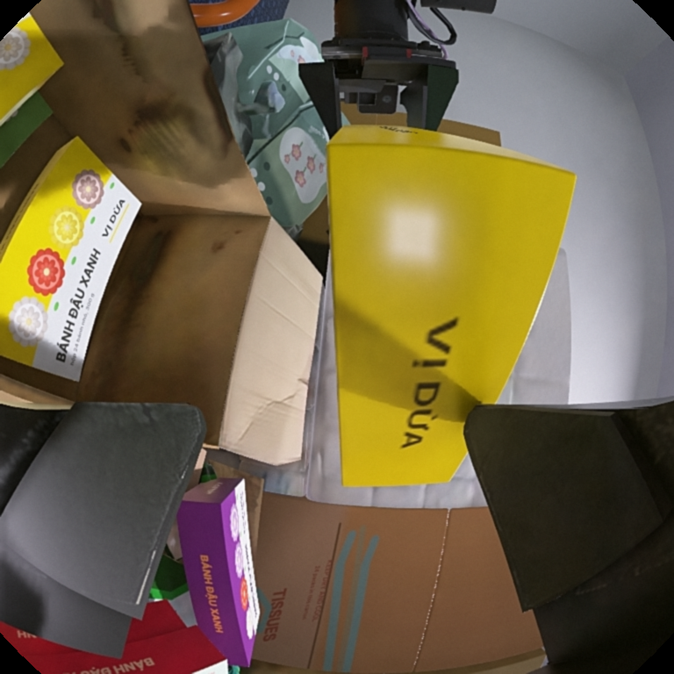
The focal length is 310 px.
Input: Relative to the yellow product box located at column 475, row 249, how far back does the purple product box located at column 223, row 577 sit?
Output: About 0.182 m
Input: Tell me which of point column 510, row 276 and point column 267, row 393 is more distant from the lens.
Output: Point column 267, row 393
Input: Distance of point column 429, row 307 from the lens?
Output: About 0.067 m
Input: How far off is point column 155, row 448 from whoever took this picture?
Output: About 0.064 m
